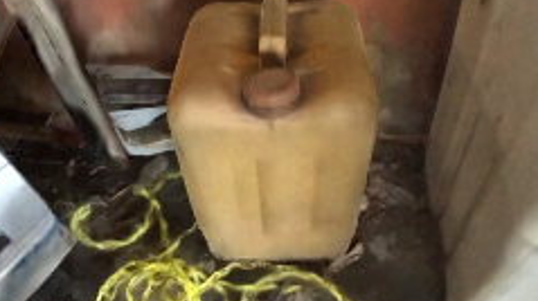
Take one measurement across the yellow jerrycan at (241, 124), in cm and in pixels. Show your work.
Actual span ≈ 22.6 cm
Edges: (168, 124), (378, 124)
Apparent span = 378 - 168 = 210 px
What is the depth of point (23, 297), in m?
0.361
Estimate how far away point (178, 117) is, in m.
0.467
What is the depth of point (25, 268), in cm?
36.3
